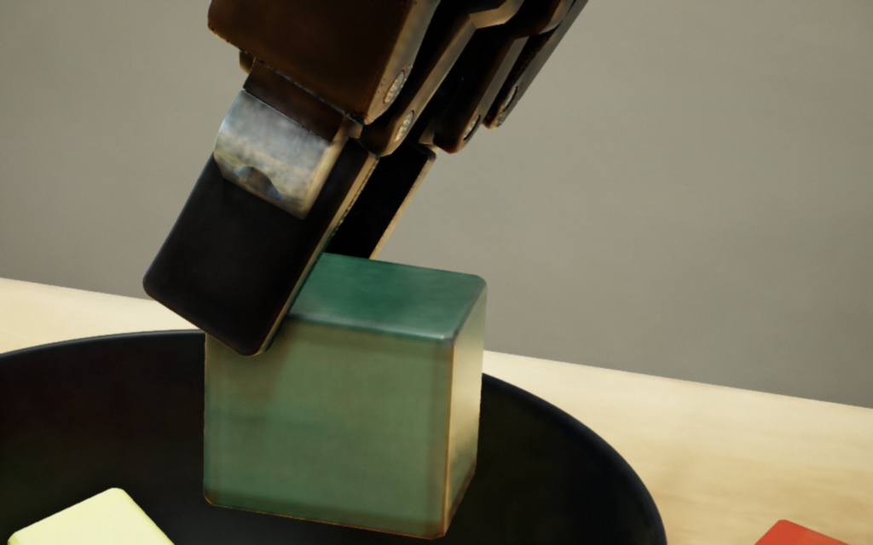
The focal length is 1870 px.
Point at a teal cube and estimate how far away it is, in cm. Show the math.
Pixel: (334, 441)
Endpoints: (204, 370), (479, 411)
Apparent size = sqrt((479 - 204)^2 + (411 - 370)^2) = 278 px
Actual size: about 4.7 cm
Depth = focal length * actual size / apparent size = 1870 * 4.7 / 278 = 31.6 cm
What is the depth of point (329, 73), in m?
0.25
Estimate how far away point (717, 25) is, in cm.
82.9
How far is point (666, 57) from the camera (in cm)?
84.1
